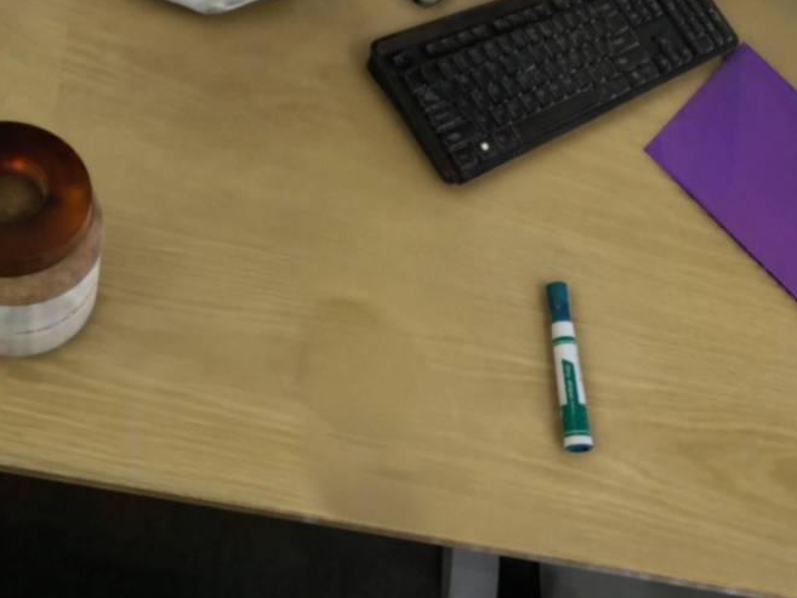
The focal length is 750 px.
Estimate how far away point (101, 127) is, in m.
0.529
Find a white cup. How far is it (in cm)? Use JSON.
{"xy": [45, 296], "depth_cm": 37.7}
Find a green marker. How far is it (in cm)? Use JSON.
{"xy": [575, 423], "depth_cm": 53.6}
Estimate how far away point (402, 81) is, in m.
0.610
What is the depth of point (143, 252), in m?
0.500
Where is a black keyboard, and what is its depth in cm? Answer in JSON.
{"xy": [500, 73], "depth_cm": 65.3}
